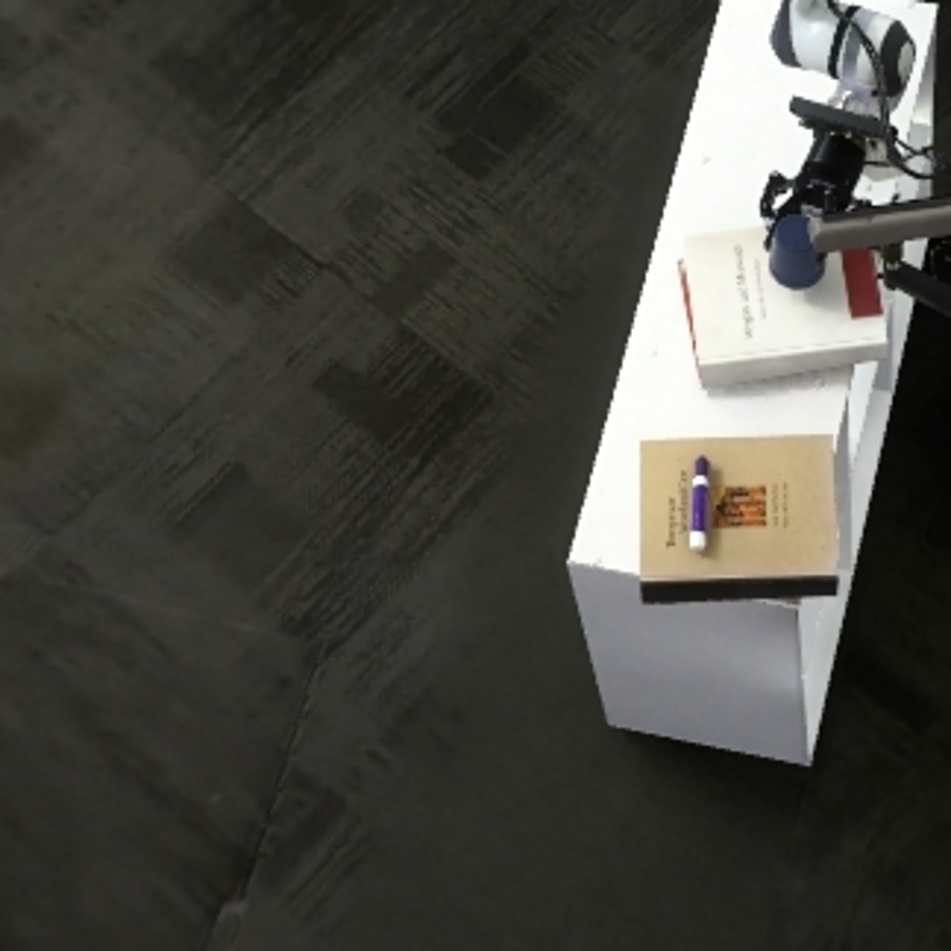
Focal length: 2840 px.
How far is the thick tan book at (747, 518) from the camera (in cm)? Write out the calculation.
Physical size ≈ 24.3 cm
Endpoints: (639, 522), (836, 516)
Size in the image = √((836 - 639)² + (522 - 516)²) = 197 px
Depth = focal length × physical size / size in the image = 2840 × 24.3 / 197 = 350.3 cm
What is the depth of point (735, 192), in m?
3.796
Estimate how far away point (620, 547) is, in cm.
355.2
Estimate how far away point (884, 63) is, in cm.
361.4
